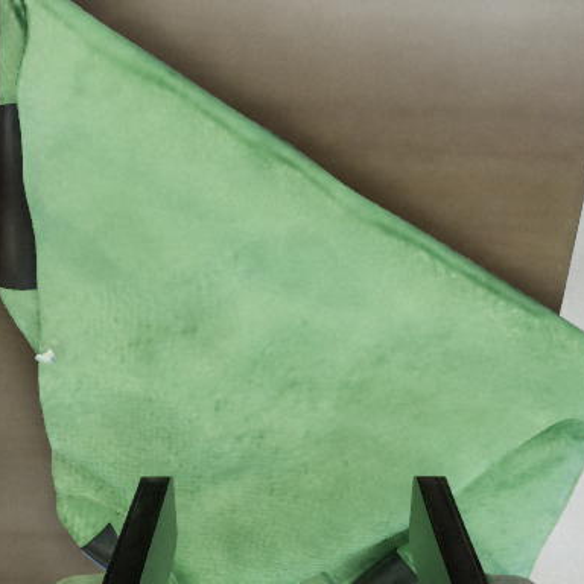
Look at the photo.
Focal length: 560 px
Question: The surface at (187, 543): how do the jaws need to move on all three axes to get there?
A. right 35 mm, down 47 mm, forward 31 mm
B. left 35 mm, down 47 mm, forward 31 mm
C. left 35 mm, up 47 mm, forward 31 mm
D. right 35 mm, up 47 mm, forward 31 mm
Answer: B

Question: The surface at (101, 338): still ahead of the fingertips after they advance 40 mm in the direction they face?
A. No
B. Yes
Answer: A

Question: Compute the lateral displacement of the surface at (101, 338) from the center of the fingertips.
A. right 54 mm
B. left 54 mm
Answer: B

